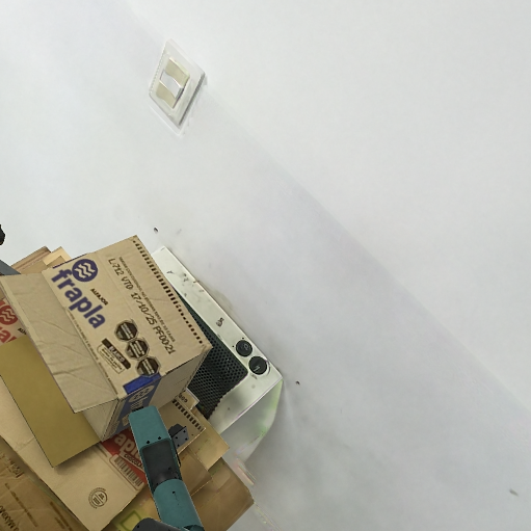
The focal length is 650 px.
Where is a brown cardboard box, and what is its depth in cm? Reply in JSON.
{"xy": [83, 311], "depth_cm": 98.0}
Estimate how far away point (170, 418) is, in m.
1.16
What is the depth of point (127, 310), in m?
1.00
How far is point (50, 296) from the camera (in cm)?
96.9
